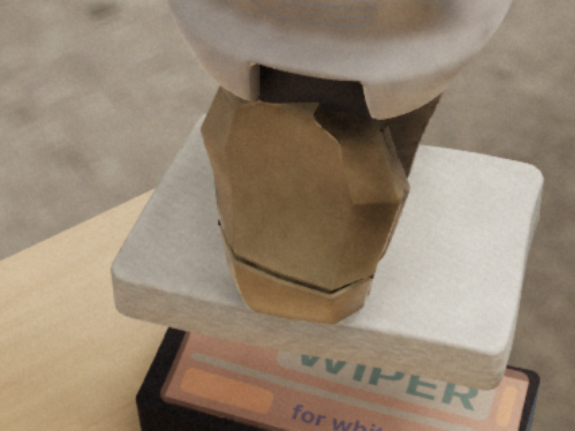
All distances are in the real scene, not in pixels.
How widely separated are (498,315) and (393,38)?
13.3cm

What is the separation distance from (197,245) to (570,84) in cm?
87.9

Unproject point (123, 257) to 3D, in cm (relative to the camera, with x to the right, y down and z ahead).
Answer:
(-4.8, 1.2, 57.0)

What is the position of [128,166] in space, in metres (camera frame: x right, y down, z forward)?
(-0.111, -0.034, 1.363)

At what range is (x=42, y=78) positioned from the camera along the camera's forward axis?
1.41 m

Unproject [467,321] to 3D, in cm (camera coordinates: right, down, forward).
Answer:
(5.1, 3.0, 55.5)

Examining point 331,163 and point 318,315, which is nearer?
point 331,163

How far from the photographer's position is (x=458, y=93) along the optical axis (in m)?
1.41

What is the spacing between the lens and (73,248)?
2.438 feet

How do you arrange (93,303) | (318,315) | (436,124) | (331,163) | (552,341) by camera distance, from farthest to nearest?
(436,124) → (552,341) → (93,303) → (318,315) → (331,163)

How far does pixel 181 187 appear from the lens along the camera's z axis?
586mm

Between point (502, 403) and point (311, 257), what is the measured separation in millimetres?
173

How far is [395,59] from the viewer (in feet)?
1.48

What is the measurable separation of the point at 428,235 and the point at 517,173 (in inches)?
1.44

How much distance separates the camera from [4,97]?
140.3 centimetres

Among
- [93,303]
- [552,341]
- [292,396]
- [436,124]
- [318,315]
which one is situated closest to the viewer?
[318,315]

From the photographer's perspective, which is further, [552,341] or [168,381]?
[552,341]

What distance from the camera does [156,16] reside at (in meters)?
1.46

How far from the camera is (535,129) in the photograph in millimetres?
1386

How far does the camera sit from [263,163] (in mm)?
505

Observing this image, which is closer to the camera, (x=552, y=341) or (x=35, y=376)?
(x=35, y=376)

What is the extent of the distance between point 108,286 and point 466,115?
27.46 inches

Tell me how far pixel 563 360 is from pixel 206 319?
725mm
